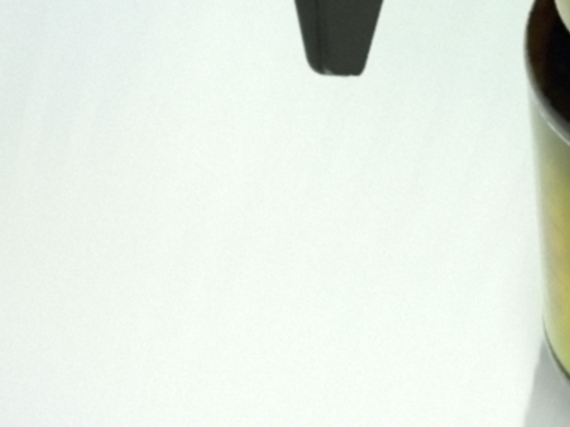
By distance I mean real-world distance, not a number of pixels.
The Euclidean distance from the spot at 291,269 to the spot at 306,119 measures 0.034 meters.
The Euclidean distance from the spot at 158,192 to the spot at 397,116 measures 0.047 meters.
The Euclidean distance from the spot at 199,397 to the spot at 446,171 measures 0.064 meters.
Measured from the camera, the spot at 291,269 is 0.525 meters away.
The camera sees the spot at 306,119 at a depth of 0.545 meters.
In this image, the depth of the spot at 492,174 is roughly 0.533 meters.
